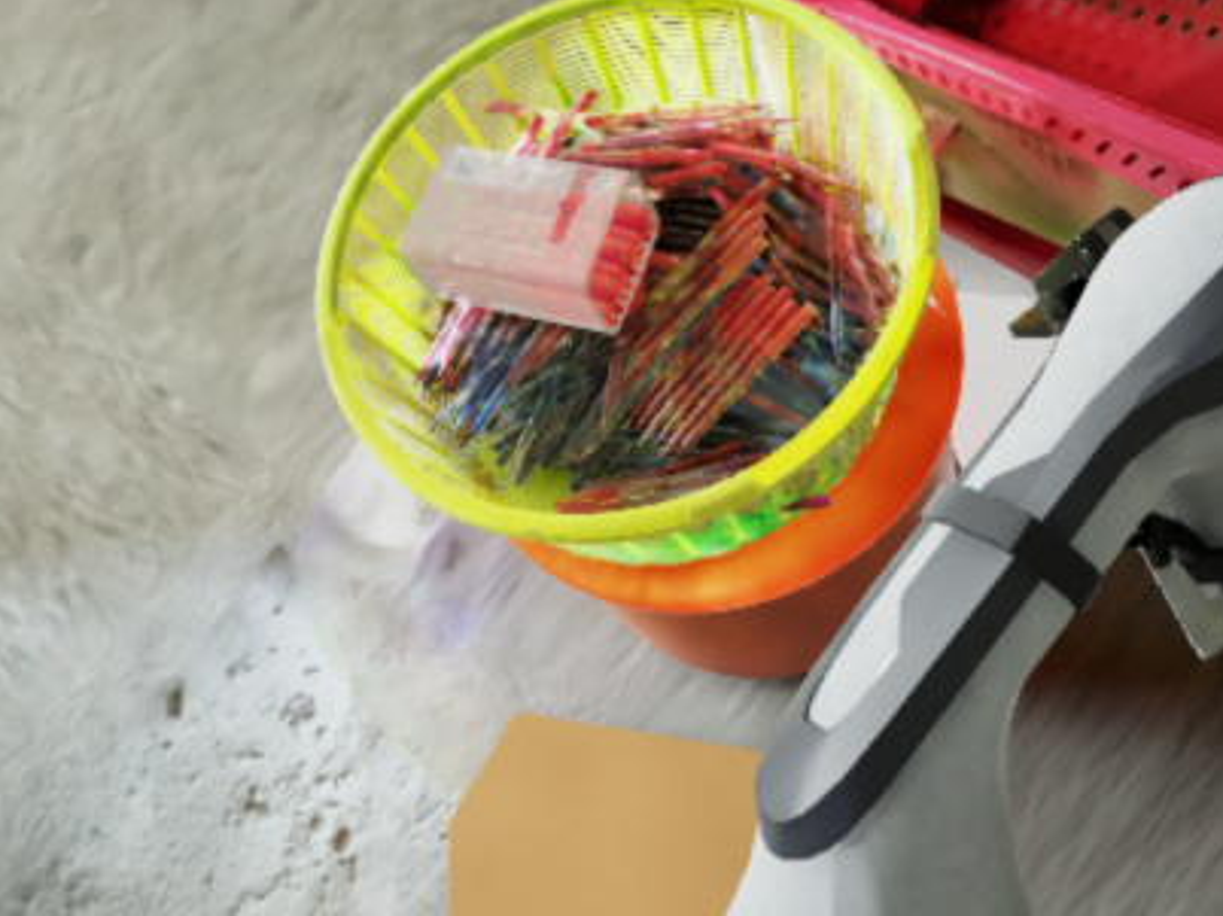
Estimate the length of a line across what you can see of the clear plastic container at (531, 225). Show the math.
Actual size ≈ 10.8 cm
Edge pixels: (513, 313), (545, 158)
Size in pixels = √((545 - 513)² + (313 - 158)²) = 158 px
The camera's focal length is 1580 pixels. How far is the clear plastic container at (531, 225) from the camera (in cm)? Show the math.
Depth = focal length · actual size / size in pixels = 1580 · 10.8 / 158 = 108.0 cm
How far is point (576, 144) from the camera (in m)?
1.122
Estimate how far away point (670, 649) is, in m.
1.277
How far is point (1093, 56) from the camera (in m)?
1.167
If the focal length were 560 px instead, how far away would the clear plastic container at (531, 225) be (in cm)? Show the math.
Depth = focal length · actual size / size in pixels = 560 · 10.8 / 158 = 38.3 cm
